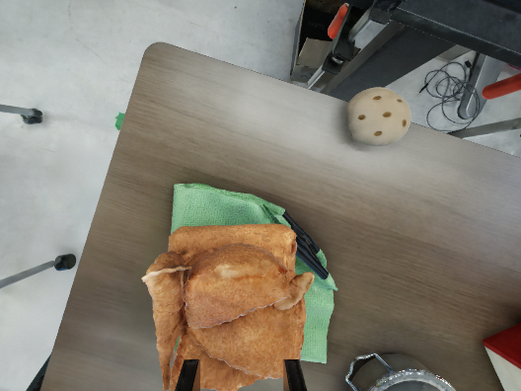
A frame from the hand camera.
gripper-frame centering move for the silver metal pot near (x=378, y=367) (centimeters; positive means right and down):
(12.5, 8.9)
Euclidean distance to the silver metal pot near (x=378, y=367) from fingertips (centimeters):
18.6
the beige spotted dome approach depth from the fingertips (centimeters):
10.1
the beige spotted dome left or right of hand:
right
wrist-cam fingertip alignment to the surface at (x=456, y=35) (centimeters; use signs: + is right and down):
(20.6, -22.3)
